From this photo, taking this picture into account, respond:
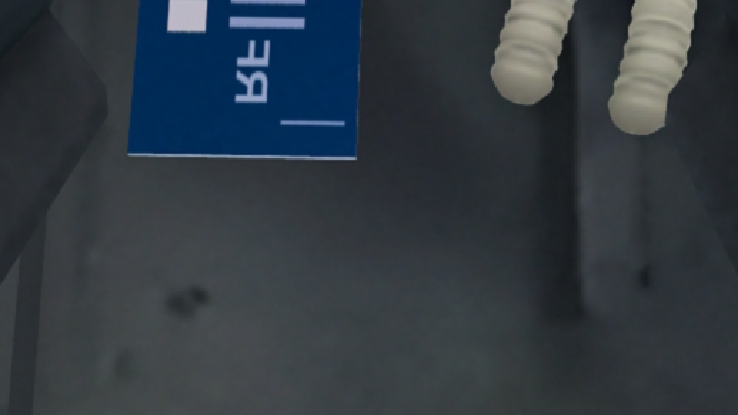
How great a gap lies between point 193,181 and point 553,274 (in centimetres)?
6.0

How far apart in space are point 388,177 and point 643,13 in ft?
0.16

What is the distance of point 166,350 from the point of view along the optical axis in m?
0.18

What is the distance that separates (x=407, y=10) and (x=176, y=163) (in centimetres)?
4.7

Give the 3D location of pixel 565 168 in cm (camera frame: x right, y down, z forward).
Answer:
(3.2, -0.6, 18.8)

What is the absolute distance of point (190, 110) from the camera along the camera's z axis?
0.620 feet

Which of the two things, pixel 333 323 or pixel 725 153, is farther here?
pixel 333 323

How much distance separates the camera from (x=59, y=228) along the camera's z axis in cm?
18.8

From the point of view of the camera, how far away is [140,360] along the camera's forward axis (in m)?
0.18

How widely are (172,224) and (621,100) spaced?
7.5cm

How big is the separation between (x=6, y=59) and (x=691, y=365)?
0.12 meters

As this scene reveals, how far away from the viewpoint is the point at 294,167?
0.19 metres

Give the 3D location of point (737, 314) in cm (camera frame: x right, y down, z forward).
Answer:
(5.8, 1.7, 18.1)

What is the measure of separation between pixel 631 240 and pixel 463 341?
0.03 m

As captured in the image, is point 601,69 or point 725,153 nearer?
point 725,153

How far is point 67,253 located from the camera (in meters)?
0.19

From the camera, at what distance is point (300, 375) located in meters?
0.18

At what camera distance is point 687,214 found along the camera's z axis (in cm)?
18.5

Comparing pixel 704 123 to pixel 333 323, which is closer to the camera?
pixel 704 123

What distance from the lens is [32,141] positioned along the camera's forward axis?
0.10 m

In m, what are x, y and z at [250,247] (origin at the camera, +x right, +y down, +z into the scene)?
(-0.019, 0.006, 0.186)
